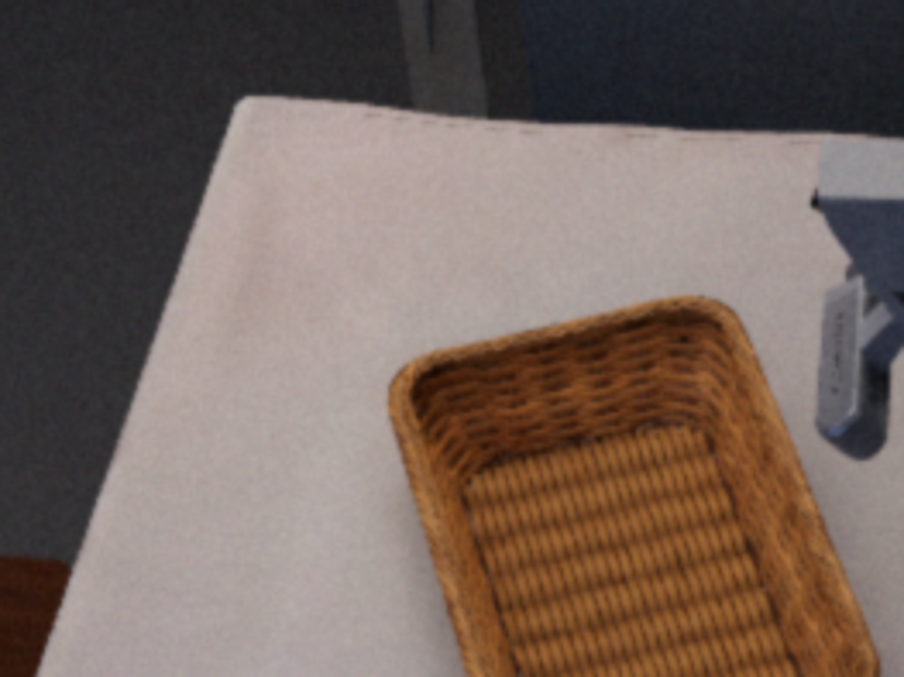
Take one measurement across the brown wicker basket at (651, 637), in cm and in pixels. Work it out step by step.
True size ≈ 19.3 cm
Opposite edges: (444, 603), (810, 494)
Size in pixels = sqrt((810 - 444)^2 + (603 - 494)^2) = 382 px
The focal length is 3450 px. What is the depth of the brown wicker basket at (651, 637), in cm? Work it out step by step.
Distance from the camera = focal length * true size / size in pixels = 3450 * 19.3 / 382 = 174.3 cm
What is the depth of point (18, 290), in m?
3.070
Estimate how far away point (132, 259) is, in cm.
308.8
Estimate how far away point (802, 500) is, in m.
1.740
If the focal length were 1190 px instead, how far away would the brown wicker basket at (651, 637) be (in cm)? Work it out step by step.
Distance from the camera = focal length * true size / size in pixels = 1190 * 19.3 / 382 = 60.1 cm
